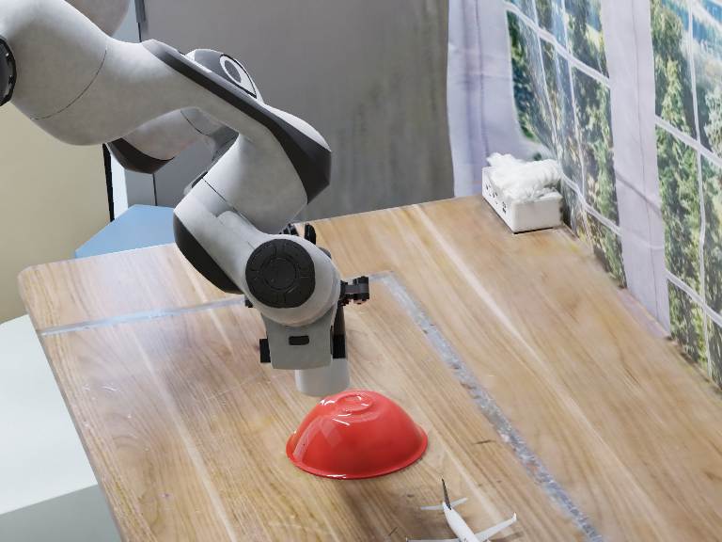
Input: camera to the red bowl at 329,439 distance pls
[metres]
Output: 3.13 metres.
Input: Which is the more distant of the crumpled tissue at 525,183 and the white toy airplane at 461,530?
Output: The crumpled tissue.
Input: What is the distance between the red bowl at 329,439 and the white toy airplane at 461,530, measured point to point in metres?
Output: 0.24 metres.
Input: Depth to the white tissue box at 552,202, please. [metres]
Output: 3.72 metres.
